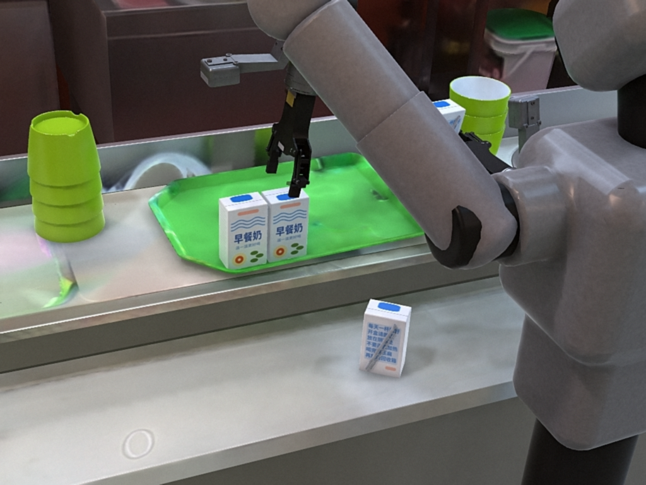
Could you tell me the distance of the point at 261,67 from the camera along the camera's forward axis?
1.306 meters

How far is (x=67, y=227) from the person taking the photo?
1.487 metres

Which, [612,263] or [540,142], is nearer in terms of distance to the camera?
[612,263]

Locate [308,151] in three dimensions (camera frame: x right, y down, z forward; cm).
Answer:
(-2.0, -12.8, 137.7)

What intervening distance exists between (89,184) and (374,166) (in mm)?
620

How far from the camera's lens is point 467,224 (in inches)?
38.01

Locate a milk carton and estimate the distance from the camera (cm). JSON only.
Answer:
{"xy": [241, 226], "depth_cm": 142.2}

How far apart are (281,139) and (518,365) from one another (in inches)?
18.36

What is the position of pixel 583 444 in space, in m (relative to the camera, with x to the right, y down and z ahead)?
(0.310, 0.240, 1.163)

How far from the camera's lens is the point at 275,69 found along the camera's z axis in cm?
131.6

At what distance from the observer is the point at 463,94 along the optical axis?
70.12 inches

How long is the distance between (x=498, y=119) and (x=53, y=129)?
0.757 meters

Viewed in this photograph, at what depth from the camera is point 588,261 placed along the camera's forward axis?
99.8 cm

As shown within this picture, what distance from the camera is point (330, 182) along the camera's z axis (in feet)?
5.576

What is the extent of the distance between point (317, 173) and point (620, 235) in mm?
825

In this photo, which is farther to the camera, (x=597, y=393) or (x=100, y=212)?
(x=100, y=212)

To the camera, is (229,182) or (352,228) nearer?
(352,228)

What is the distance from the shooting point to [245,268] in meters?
1.435
